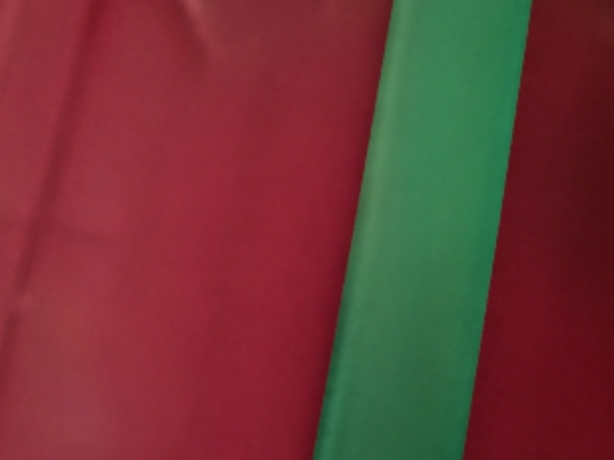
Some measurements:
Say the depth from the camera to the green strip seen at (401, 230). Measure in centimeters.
16.8 centimetres
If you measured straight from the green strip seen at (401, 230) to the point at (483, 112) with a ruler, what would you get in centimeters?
1.9 centimetres
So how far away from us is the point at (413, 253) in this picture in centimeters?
16.7 centimetres
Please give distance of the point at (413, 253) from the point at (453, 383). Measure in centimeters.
1.6 centimetres
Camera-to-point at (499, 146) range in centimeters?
17.2 centimetres
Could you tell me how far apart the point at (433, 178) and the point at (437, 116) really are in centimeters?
0.8 centimetres
